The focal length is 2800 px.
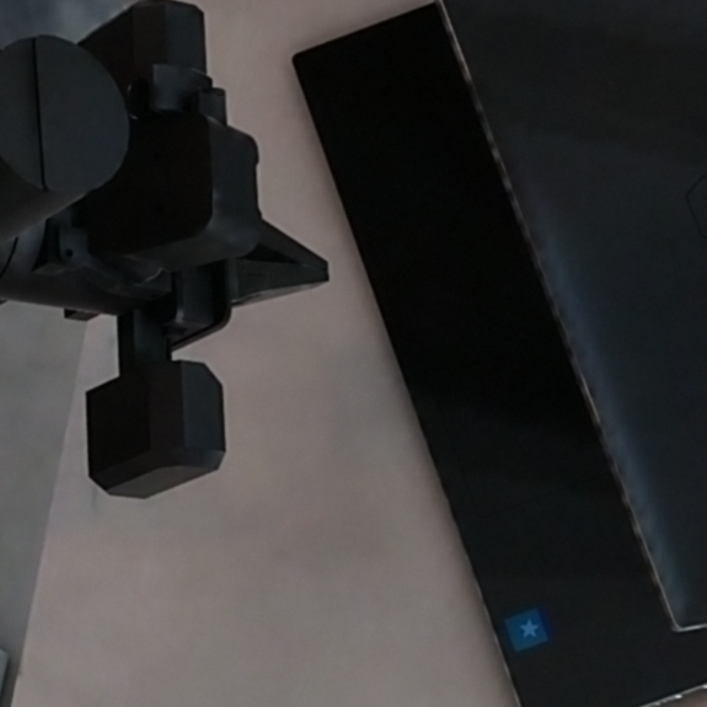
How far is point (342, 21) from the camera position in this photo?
1457 millimetres

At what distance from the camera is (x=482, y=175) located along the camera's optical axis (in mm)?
1406

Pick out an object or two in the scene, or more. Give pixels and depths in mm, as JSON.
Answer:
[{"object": "black laptop", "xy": [569, 111], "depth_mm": 1257}]

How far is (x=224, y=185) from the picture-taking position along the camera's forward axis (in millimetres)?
1000

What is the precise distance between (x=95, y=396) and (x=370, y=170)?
0.39m

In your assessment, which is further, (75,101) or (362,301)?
(362,301)

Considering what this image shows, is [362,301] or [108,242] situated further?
[362,301]

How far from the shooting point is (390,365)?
140.6 cm

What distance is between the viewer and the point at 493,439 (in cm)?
137.1

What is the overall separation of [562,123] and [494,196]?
156mm

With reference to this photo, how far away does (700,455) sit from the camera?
3.960ft

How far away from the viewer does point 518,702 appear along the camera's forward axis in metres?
1.34

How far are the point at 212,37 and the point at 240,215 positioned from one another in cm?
47.7

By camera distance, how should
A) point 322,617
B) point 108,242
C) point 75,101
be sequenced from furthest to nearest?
point 322,617
point 108,242
point 75,101

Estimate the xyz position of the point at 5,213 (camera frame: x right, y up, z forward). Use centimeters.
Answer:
(-11.8, 4.8, 94.9)

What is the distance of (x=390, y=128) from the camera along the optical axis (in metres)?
1.42

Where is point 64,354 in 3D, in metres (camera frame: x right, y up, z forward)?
(-0.229, -0.001, 2.215)

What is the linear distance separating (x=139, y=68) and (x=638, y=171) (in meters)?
0.33
